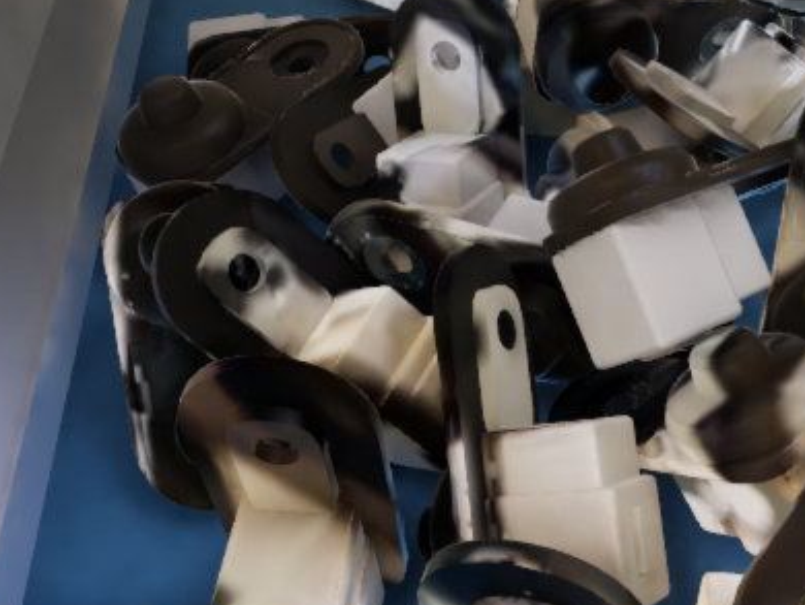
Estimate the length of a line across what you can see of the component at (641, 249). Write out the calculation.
True size: about 3.3 cm
Endpoints: (543, 243), (763, 258)
Size in pixels = sqrt((763 - 543)^2 + (258 - 243)^2) = 221 px
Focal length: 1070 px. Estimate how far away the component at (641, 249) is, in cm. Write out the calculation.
Depth = focal length * true size / size in pixels = 1070 * 3.3 / 221 = 16.0 cm
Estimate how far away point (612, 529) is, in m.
0.135
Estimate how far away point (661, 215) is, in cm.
15.3
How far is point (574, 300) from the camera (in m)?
0.161
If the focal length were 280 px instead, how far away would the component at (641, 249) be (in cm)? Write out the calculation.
Depth = focal length * true size / size in pixels = 280 * 3.3 / 221 = 4.2 cm
